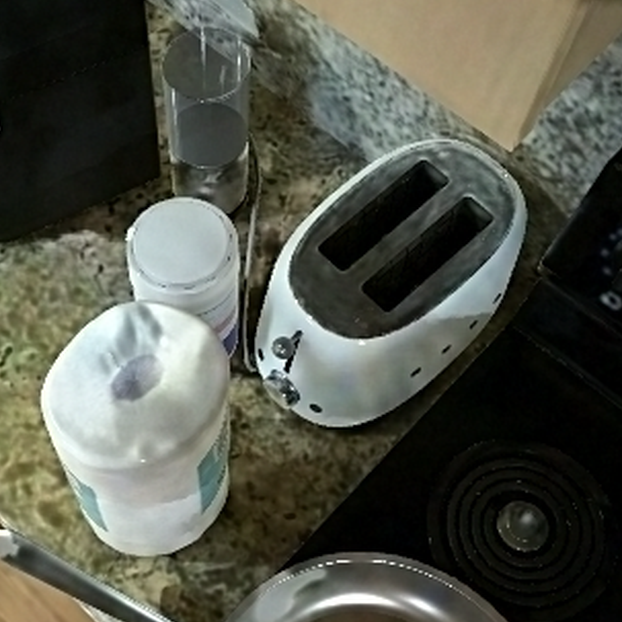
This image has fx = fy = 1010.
> what is distance between the stove coil near [522, 534] and the white toaster near [337, 300]
285 millimeters
> Please report the distance between the lens and the white toaster near [337, 300].
928 millimeters
